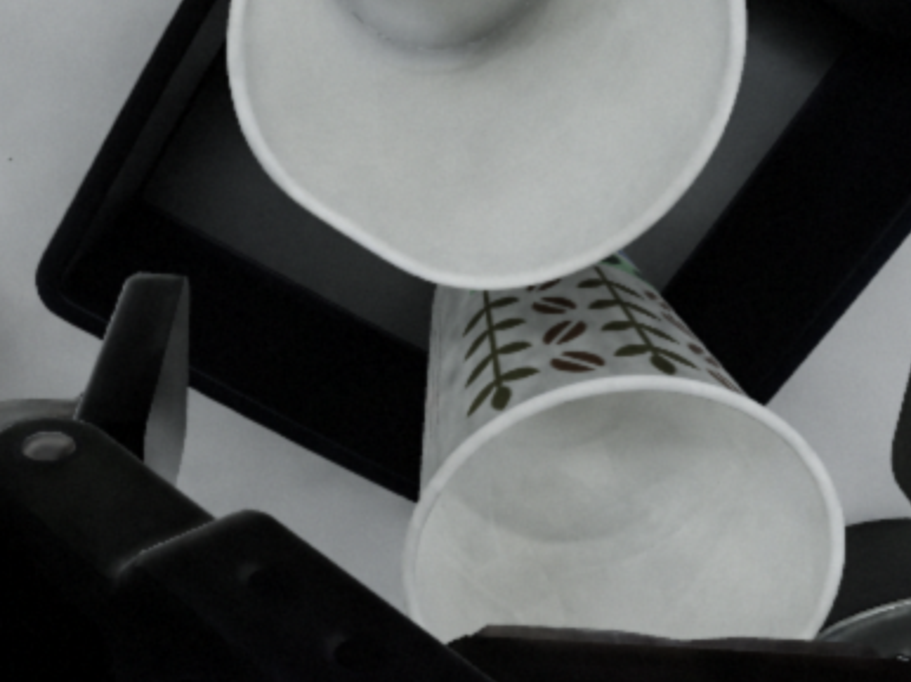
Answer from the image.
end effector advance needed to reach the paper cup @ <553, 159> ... 10.7 centimeters.
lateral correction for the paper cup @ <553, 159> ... Right.
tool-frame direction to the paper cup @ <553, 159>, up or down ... Down.
